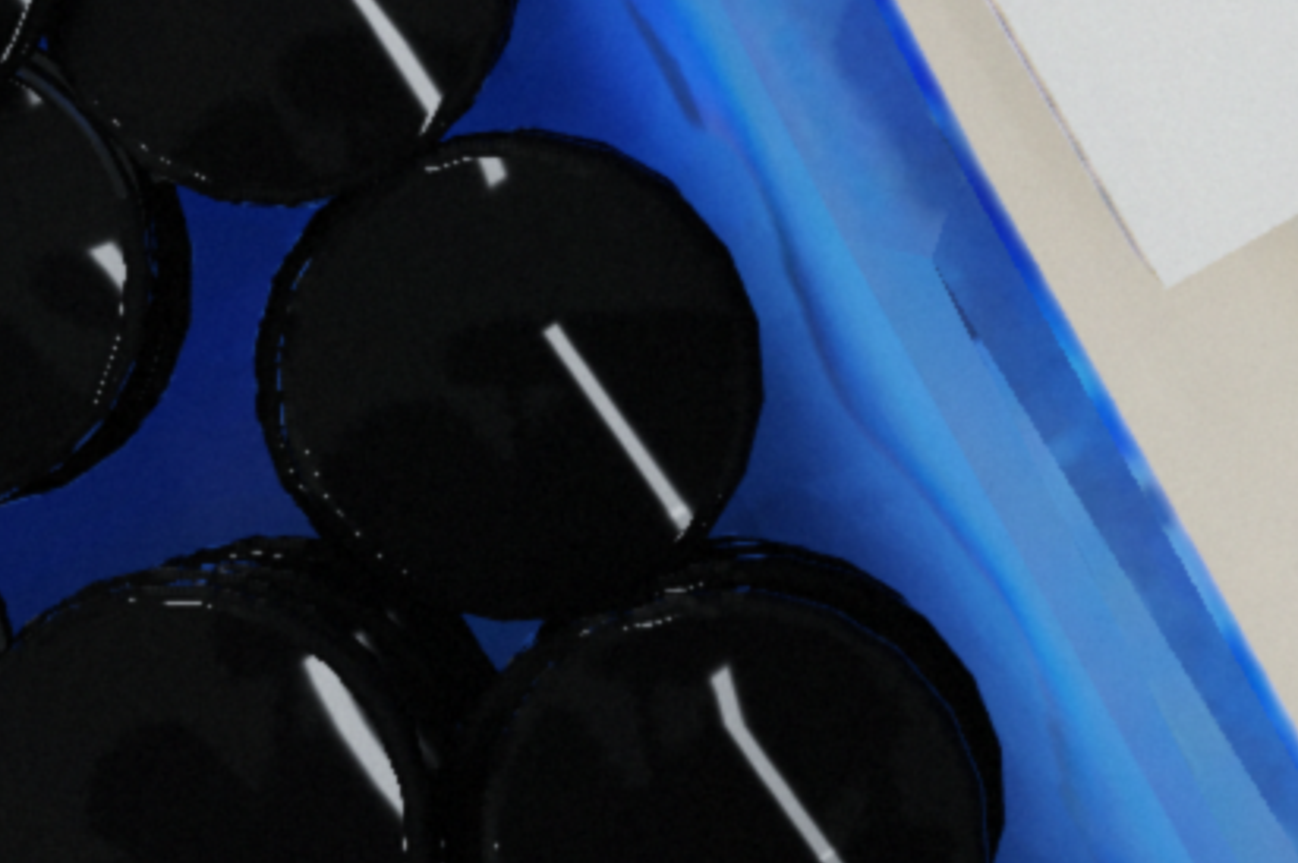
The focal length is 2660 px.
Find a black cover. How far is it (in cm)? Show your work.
Position in the image: (584, 348)
Endpoints: (365, 191), (676, 563)
Size in the image = √((676 - 365)² + (563 - 191)²) = 485 px
Physical size ≈ 3.6 cm
Distance = focal length × physical size / size in the image = 2660 × 3.6 / 485 = 19.7 cm
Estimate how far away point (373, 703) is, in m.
0.193
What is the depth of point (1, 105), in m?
0.201
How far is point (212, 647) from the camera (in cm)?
19.3
